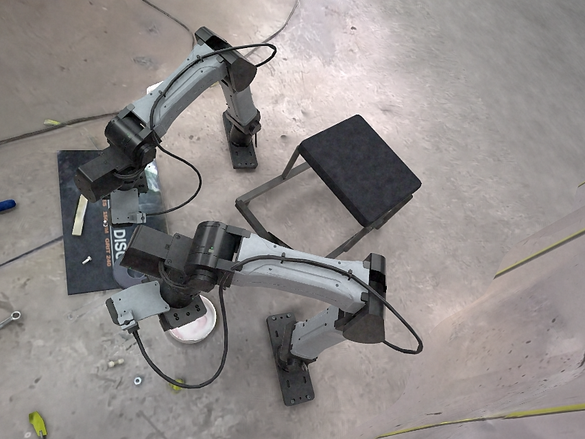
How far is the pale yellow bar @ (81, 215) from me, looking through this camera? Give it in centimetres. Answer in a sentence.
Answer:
I'd say 94.6 cm.
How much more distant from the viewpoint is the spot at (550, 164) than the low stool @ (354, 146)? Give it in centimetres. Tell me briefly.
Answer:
Around 67.5 cm, I think.
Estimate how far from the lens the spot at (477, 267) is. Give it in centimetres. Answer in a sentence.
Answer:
That's 128.8 cm.
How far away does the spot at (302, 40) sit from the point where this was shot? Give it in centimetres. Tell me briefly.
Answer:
Roughly 155.1 cm.
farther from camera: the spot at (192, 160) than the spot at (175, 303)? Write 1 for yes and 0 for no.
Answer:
1
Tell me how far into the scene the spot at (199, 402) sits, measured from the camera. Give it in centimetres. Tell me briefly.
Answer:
About 85.0 cm.
